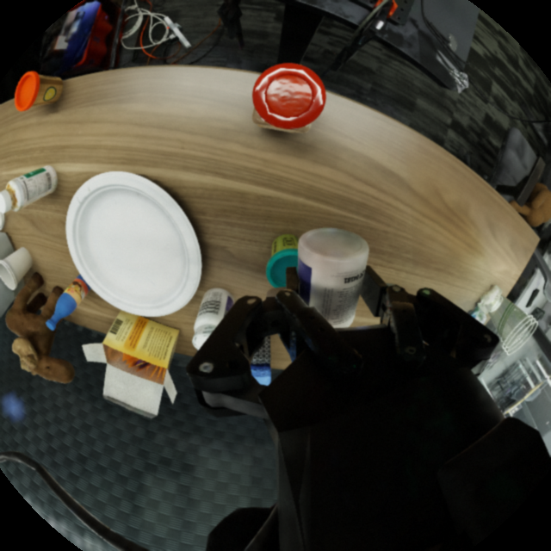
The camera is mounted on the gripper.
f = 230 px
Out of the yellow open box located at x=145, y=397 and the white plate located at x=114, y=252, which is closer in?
the white plate
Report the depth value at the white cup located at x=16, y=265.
22.5cm
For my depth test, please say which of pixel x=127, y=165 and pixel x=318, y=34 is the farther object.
pixel x=318, y=34
